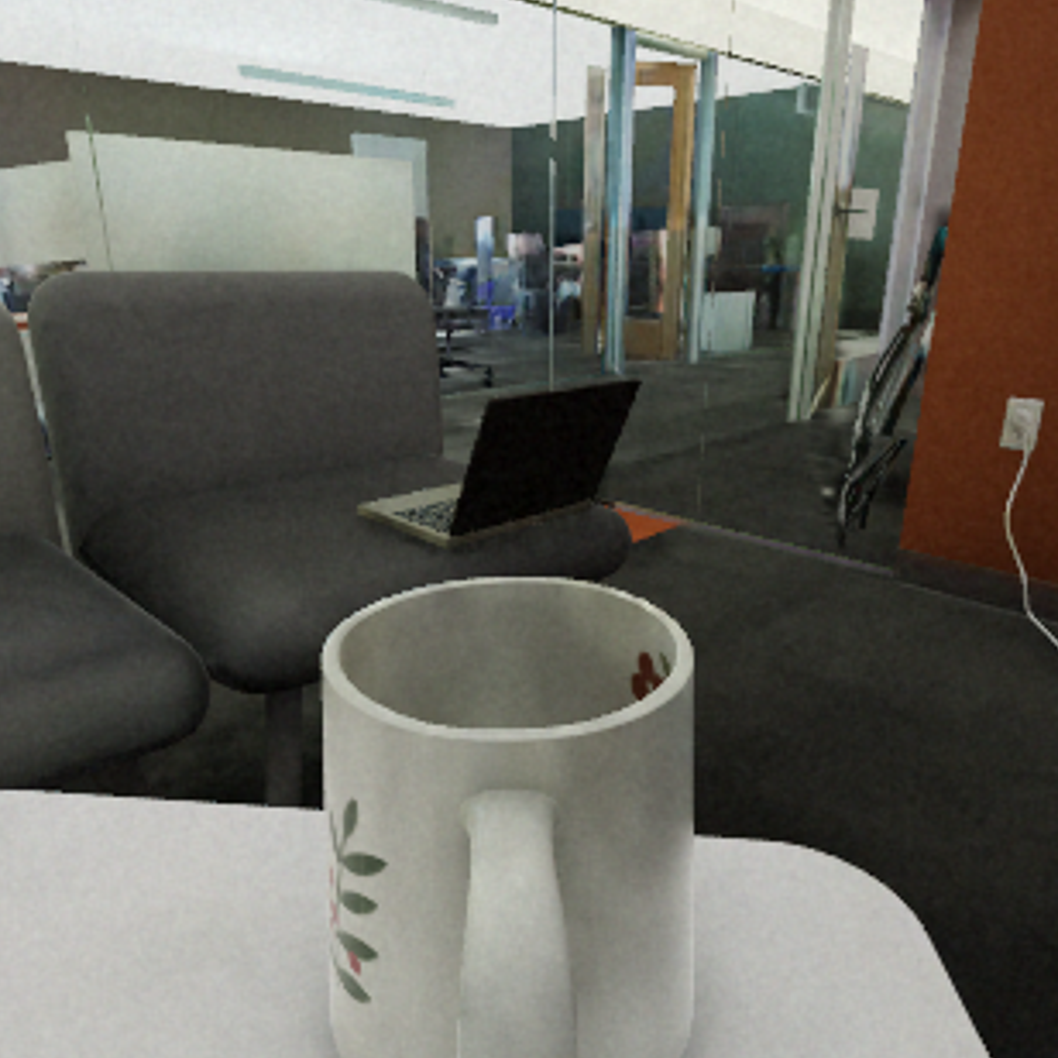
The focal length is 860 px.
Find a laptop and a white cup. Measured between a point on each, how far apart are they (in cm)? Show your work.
Laptop: pixel (541, 468), depth ≈ 116.2 cm
White cup: pixel (489, 1032), depth ≈ 13.2 cm
Offset across the image ≈ 19.8 cm
Depth offset = 116.2 − 13.2 = 103.0 cm
Total distance = √(offset across the image² + depth offset²) = √(19.8² + 103.0²) = 104.9 cm
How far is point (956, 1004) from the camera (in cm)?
23.5
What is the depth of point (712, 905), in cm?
27.0
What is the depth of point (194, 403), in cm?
138.6
